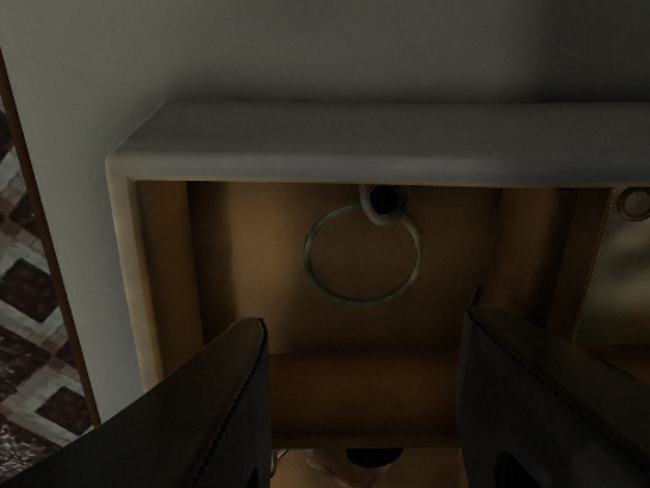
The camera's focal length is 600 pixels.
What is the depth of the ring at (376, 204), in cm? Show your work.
Real size ≈ 1.8 cm
Opposite edges: (303, 245), (423, 245)
Apparent size = 423 - 303 = 120 px
Depth = focal length · real size / apparent size = 600 · 1.8 / 120 = 9.0 cm
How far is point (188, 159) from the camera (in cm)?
6.3
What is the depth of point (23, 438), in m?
1.179
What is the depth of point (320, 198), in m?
0.087
